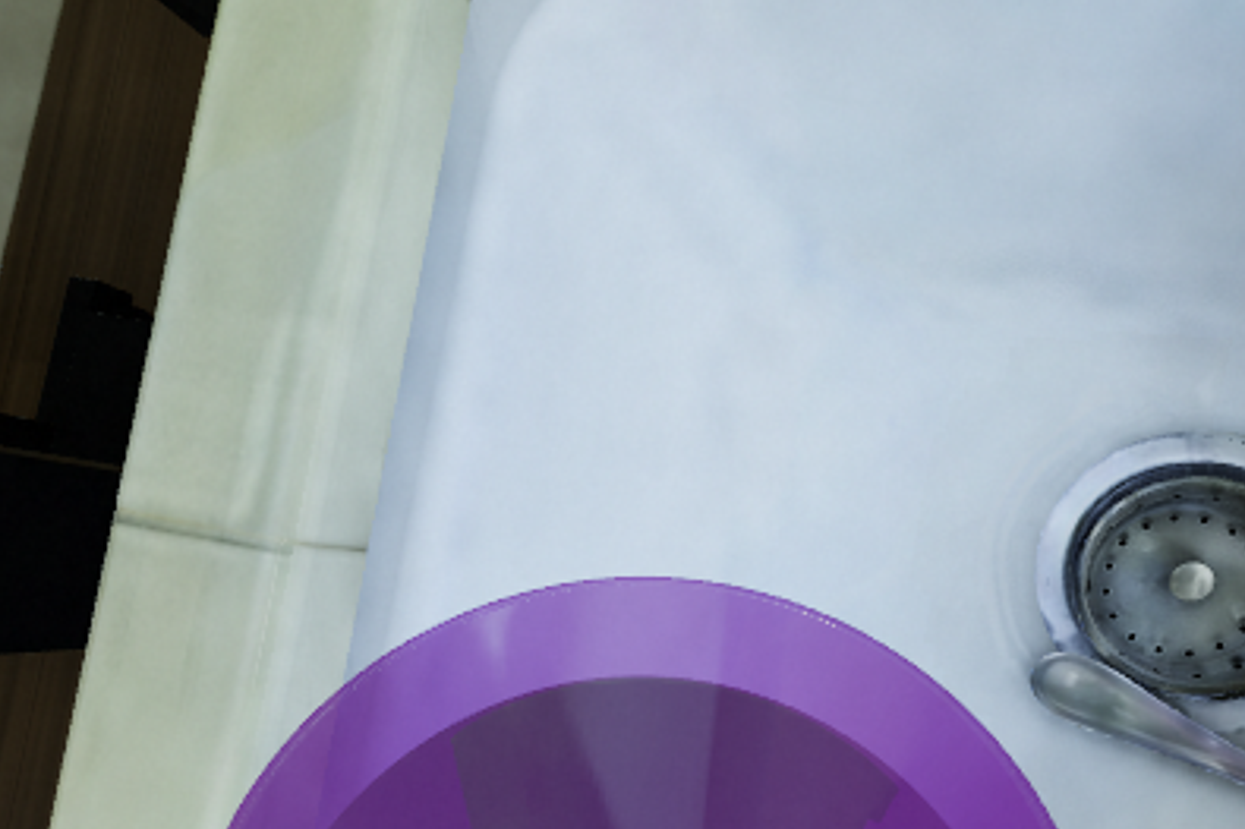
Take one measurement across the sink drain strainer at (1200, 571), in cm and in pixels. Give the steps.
Actual span ≈ 8.3 cm
Endpoints: (1200, 475), (1200, 695)
Apparent span = 695 - 475 = 220 px
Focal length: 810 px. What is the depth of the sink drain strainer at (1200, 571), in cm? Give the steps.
Depth = focal length × actual span / apparent span = 810 × 8.3 / 220 = 30.6 cm
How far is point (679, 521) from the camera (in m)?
0.344
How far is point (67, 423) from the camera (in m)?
1.179
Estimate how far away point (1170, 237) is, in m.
0.289
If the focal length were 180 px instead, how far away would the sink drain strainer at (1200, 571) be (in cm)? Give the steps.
Depth = focal length × actual span / apparent span = 180 × 8.3 / 220 = 6.8 cm
